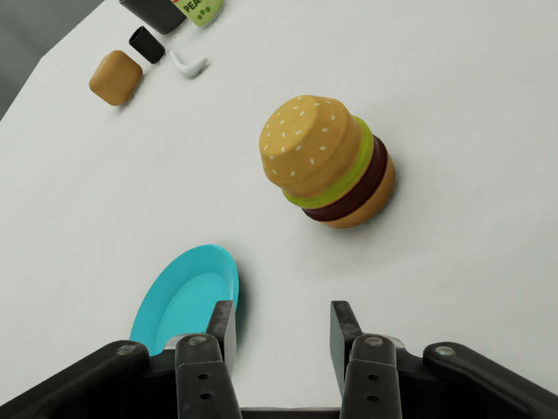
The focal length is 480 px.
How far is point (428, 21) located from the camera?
0.949ft

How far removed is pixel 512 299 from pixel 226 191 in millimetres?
214

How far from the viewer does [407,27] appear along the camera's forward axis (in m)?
0.30

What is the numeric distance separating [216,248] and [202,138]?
0.507ft

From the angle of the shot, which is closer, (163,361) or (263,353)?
(163,361)

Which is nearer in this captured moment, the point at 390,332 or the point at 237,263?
the point at 390,332

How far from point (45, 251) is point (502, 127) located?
492 millimetres

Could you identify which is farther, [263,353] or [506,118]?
[263,353]

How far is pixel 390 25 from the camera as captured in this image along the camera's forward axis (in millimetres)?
314

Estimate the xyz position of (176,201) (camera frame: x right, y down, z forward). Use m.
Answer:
(-0.083, -0.007, 0.387)

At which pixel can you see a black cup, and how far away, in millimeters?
(154, 54), 610 millimeters

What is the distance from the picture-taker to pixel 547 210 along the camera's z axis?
0.18m

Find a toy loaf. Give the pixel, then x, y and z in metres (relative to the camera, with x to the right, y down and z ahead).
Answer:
[116,89], at (-0.203, -0.151, 0.597)

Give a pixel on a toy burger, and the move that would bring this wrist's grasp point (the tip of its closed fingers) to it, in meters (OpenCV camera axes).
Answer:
(316, 149), offset (0.015, -0.070, 0.025)

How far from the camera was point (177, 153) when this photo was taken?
1.422ft

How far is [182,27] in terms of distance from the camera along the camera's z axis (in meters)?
0.63

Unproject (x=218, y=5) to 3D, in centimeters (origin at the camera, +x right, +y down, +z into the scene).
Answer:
(-7.0, -23.5, 55.1)

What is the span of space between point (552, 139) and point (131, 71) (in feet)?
1.75

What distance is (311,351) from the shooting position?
22.1 cm

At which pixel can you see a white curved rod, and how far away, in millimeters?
(194, 69), 495 millimeters

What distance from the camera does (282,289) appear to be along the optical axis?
0.26 metres
